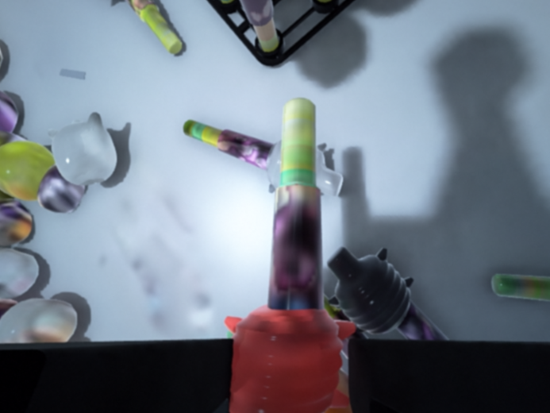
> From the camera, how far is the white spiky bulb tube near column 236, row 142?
About 13.4 cm.
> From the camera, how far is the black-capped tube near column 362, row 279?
About 11.0 cm.
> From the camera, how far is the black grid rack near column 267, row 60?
About 14.5 cm.
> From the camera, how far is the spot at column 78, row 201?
About 16.4 cm.
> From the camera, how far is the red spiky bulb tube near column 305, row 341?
About 5.5 cm.
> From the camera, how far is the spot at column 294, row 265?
About 6.3 cm.
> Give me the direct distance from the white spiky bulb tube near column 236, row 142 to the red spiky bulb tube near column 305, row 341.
The distance is about 9.9 cm.
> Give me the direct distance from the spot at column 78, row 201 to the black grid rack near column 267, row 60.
Around 13.2 cm, point to point.
